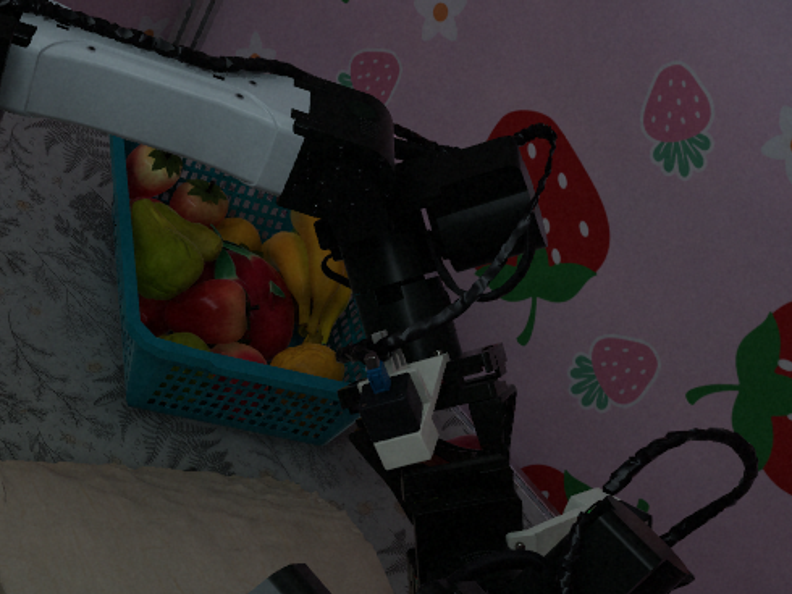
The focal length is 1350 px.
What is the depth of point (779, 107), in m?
1.099
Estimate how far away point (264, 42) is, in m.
1.521
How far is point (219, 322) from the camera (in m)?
1.180
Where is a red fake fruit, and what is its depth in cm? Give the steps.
Location: (214, 315)
Edges: (165, 311), (250, 311)
Apparent span = 250 − 165 = 85 px
Physical span ≈ 7.6 cm
Depth = focal length × physical span / apparent span = 1350 × 7.6 / 85 = 120.7 cm
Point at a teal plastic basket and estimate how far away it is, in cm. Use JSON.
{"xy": [149, 360], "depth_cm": 110.9}
